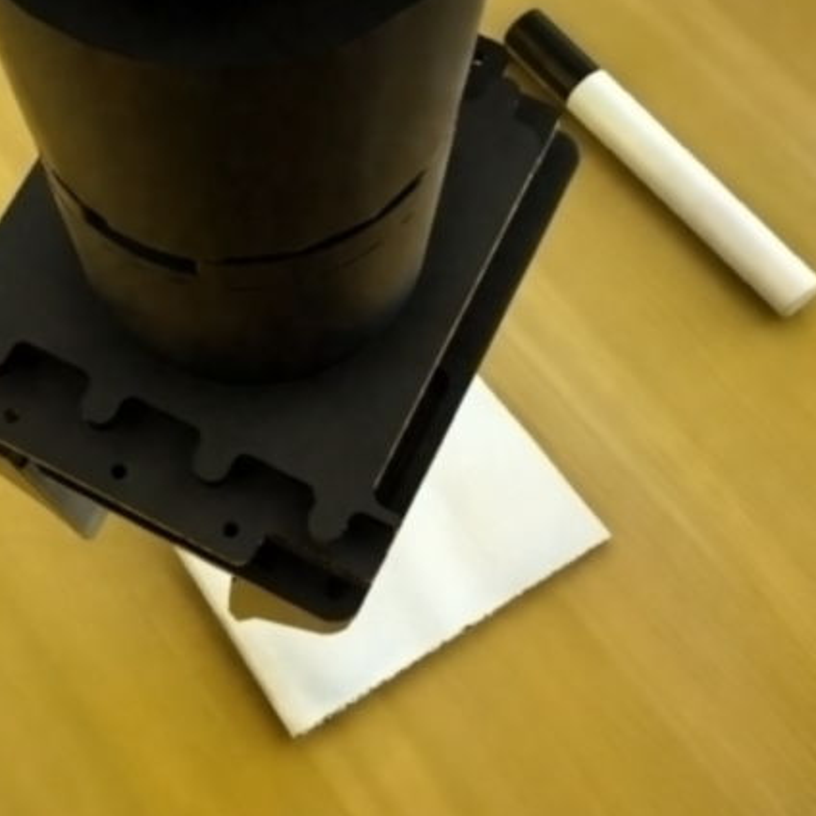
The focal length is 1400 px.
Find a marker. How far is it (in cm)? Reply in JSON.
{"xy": [701, 191], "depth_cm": 47.2}
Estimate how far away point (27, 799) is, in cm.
37.9
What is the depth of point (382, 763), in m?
0.388
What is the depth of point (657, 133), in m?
0.483
